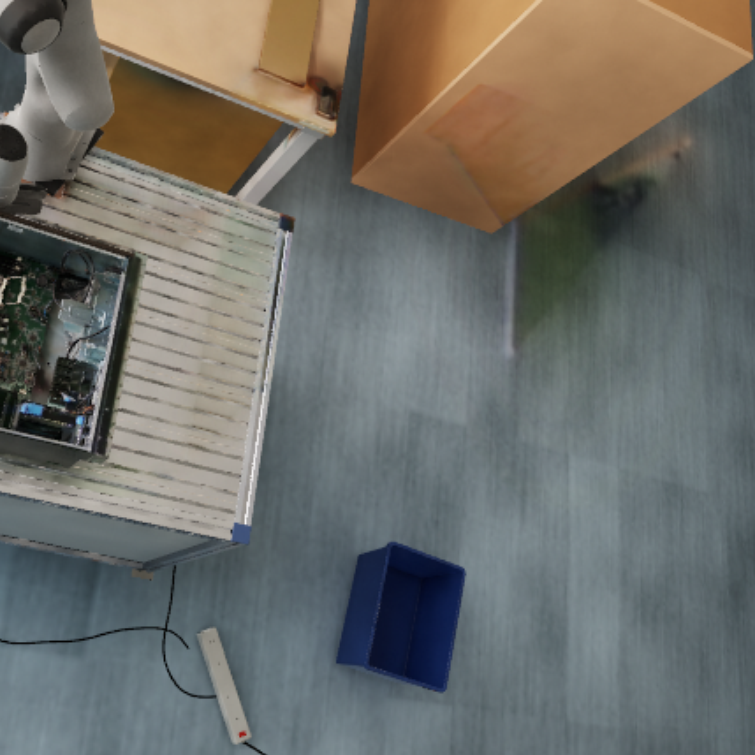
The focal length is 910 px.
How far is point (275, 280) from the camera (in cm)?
214.1
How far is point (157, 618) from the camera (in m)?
2.685
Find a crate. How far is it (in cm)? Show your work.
Pixel: (419, 641)
Edge pixels: (389, 680), (417, 551)
Span in the image = √((417 - 389)² + (680 - 551)²) = 132 px
True span ≈ 41.1 cm
Distance = focal length · true span / span in the image = 910 · 41.1 / 132 = 283.3 cm
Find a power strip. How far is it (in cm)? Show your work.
Pixel: (233, 710)
Edge pixels: (205, 630), (242, 742)
Span in the image = √((242 - 205)² + (742 - 630)²) = 118 px
True span ≈ 34.2 cm
Distance = focal length · true span / span in the image = 910 · 34.2 / 118 = 263.7 cm
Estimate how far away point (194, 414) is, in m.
1.976
